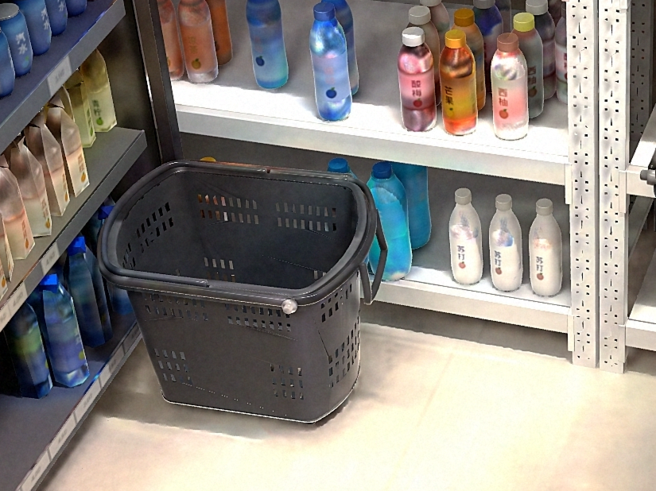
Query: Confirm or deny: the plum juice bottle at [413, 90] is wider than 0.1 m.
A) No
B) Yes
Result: A) No
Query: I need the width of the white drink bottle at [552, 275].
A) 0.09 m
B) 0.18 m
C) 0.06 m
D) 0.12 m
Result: C) 0.06 m
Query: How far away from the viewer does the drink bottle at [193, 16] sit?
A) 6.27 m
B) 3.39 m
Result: B) 3.39 m
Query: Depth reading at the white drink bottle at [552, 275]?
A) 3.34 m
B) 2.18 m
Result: A) 3.34 m
